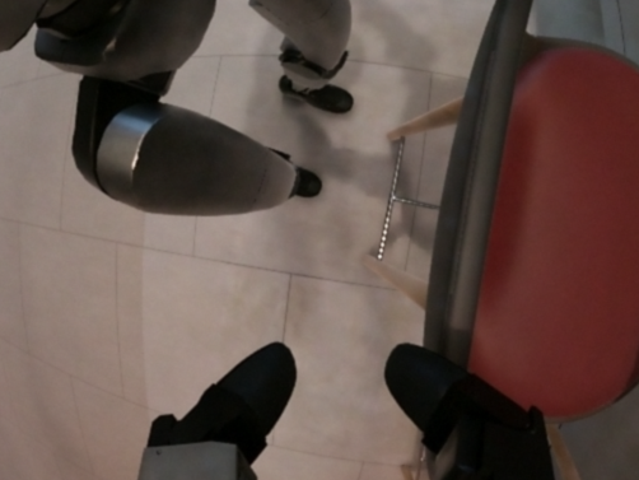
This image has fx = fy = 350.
For this image, is the point at (306, 479) less than 200 cm away from the camera?
yes
Using depth, how far is the point at (88, 122) from the chair at (575, 301)?
46.3 cm
How far does the camera sit from the point at (125, 294)?
103.5 cm
Let me know the depth of the chair at (575, 301).
28.2 cm
Compare the depth of the point at (565, 206) and the point at (360, 456). Which is farther?
the point at (360, 456)
